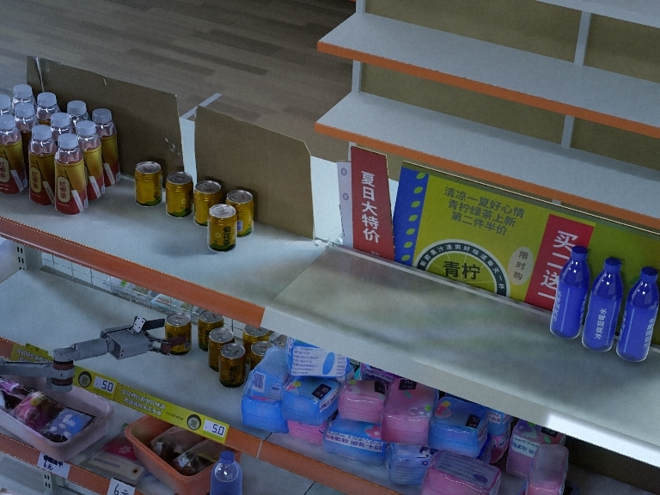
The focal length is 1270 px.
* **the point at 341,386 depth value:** 2.79 m
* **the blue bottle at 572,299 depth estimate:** 2.54 m
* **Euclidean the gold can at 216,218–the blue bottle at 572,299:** 0.78 m
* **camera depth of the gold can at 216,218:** 2.76 m
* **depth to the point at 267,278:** 2.73 m
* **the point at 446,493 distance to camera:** 2.64 m
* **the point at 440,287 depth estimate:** 2.74 m
